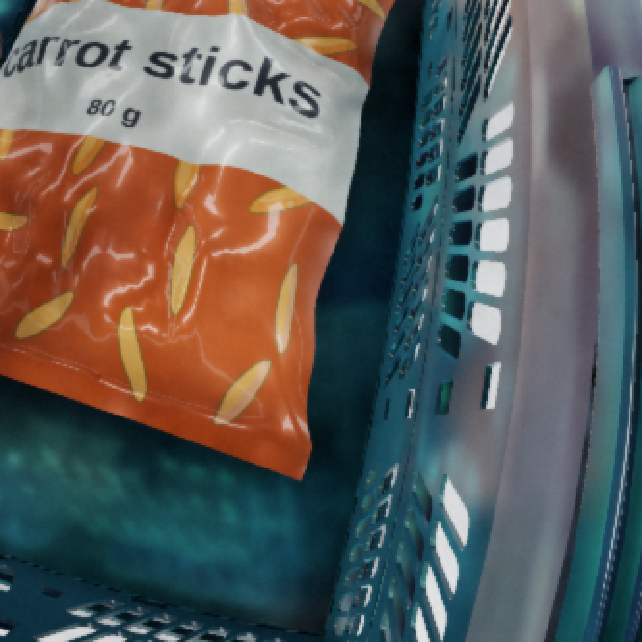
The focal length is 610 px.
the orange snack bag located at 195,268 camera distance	16.3 cm.
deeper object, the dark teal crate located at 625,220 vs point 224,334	Point 224,334.
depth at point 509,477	7.7 cm.
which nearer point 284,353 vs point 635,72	Point 635,72.
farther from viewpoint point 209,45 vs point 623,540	Point 209,45.
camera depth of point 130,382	18.0 cm.
